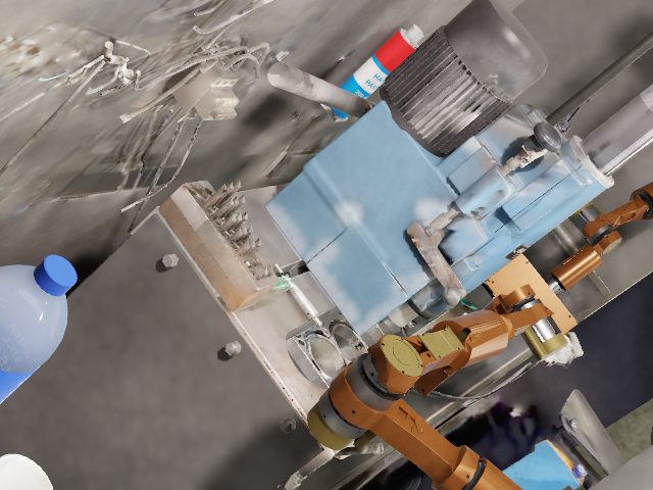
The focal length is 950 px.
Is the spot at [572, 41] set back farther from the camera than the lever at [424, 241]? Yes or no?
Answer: Yes
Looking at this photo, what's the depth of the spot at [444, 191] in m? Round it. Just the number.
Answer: 1.4
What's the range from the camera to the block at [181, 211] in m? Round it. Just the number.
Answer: 1.3
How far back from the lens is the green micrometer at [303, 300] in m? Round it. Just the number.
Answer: 1.4
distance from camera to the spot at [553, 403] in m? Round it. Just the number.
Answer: 2.8
